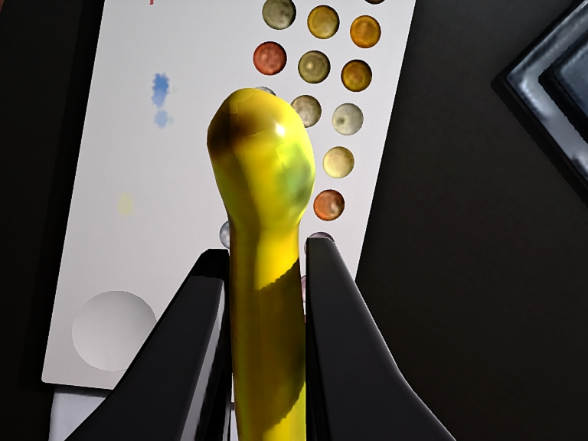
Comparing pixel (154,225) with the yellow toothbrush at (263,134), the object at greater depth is pixel (154,225).
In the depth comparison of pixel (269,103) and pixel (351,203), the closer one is pixel (269,103).
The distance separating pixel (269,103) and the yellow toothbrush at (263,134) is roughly 0.3 centimeters.
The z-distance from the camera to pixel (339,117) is 28.9 centimeters.
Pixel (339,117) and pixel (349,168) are 1.7 centimeters apart.
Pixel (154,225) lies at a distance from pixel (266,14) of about 7.2 centimeters.
